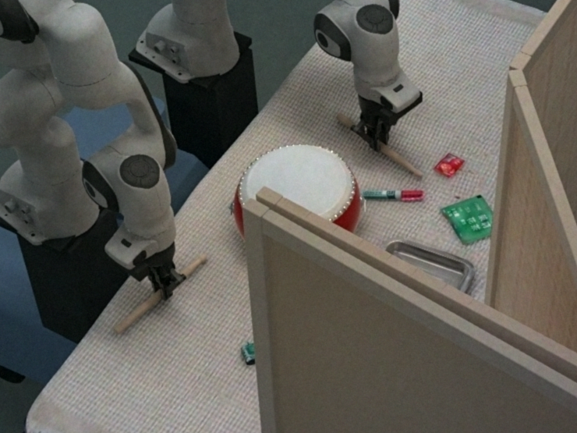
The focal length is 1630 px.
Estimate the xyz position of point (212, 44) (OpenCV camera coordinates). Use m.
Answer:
(-0.156, -0.355, 3.358)

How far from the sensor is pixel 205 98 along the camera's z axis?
3439 millimetres

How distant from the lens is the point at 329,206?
118.09 inches

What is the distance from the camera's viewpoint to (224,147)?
11.620 feet

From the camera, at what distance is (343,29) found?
303.2 cm

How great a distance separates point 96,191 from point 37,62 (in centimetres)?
24.6

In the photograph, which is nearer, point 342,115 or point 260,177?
point 260,177

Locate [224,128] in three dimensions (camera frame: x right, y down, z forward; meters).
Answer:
(-0.138, -0.189, 3.502)

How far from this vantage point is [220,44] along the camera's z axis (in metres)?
3.370

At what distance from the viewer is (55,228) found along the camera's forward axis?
3126 mm

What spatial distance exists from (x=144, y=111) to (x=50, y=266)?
0.538m

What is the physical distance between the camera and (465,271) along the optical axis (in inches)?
119.76

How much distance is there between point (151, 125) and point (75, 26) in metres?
0.305

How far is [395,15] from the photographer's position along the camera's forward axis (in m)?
3.115

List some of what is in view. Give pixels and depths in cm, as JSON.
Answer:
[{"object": "wooden drumstick", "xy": [137, 313], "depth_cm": 301.3}, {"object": "green packet", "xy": [469, 216], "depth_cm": 312.8}]

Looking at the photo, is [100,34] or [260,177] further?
[260,177]

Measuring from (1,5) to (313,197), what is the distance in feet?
2.400

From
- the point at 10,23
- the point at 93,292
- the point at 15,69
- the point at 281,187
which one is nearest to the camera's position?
the point at 10,23
